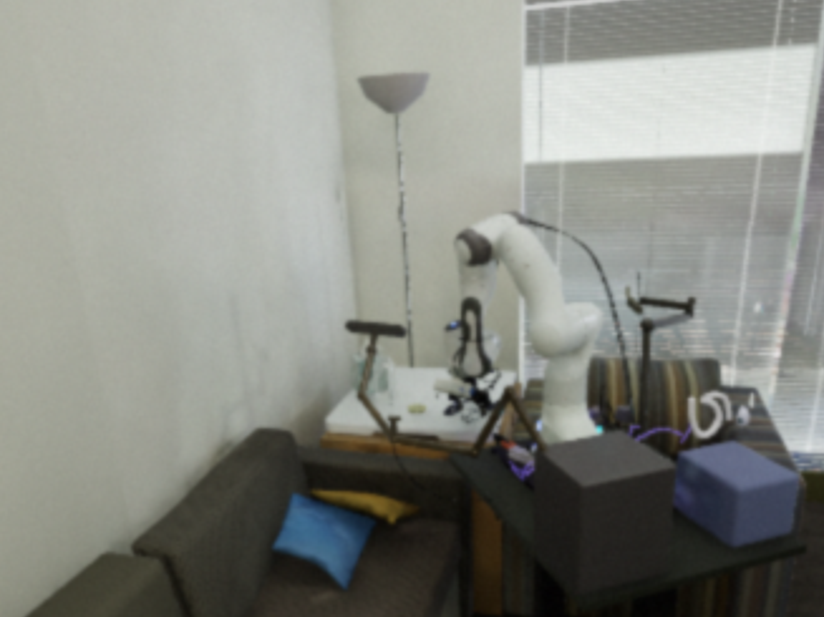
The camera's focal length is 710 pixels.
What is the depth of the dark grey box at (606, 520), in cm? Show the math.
Real size: about 31.9 cm
Edge pixels: (606, 433), (606, 588)
Apparent size = 588 - 433 = 155 px
Depth = focal length * real size / apparent size = 710 * 31.9 / 155 = 146.1 cm
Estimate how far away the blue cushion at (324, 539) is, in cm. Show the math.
Real size: about 24.4 cm
Edge pixels: (282, 522), (360, 555)
Apparent size = sqrt((360 - 282)^2 + (555 - 522)^2) = 85 px
Depth = focal length * real size / apparent size = 710 * 24.4 / 85 = 203.8 cm
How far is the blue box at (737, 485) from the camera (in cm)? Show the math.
Real size: about 21.3 cm
Edge pixels: (712, 533), (755, 452)
Apparent size = sqrt((755 - 712)^2 + (533 - 452)^2) = 92 px
Depth = focal length * real size / apparent size = 710 * 21.3 / 92 = 164.4 cm
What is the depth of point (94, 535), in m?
1.704
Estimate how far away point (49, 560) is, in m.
1.566
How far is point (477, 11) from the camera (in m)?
2.811
